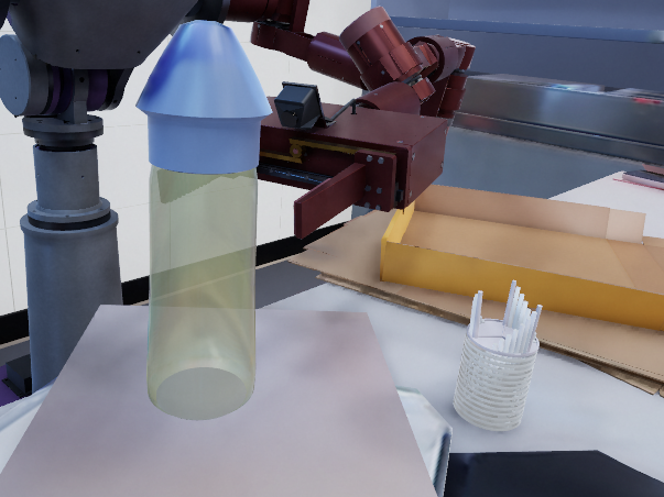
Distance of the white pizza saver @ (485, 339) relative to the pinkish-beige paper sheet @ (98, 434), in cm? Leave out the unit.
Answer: 23.8
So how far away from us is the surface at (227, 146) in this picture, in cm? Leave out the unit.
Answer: 28.4
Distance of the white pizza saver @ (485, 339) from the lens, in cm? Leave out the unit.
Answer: 36.6
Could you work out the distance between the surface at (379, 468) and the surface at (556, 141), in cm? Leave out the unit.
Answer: 184.6
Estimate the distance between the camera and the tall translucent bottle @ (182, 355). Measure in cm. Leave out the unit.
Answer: 31.8
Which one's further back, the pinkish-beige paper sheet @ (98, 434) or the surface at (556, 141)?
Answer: surface at (556, 141)
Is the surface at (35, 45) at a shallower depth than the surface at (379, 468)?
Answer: No
